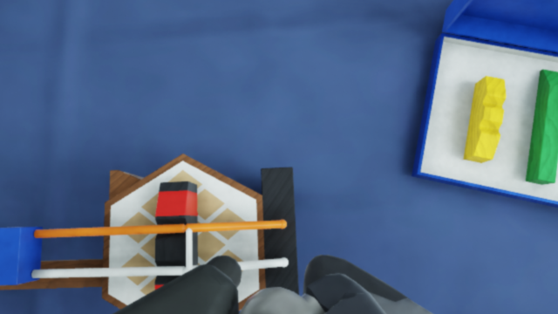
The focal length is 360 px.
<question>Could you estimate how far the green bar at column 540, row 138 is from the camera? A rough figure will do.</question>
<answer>24 centimeters.</answer>
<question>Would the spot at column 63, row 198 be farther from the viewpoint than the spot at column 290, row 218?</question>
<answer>Yep.</answer>
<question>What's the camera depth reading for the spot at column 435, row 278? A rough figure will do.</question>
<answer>24 centimeters.</answer>
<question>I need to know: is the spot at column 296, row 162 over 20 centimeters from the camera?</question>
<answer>Yep.</answer>
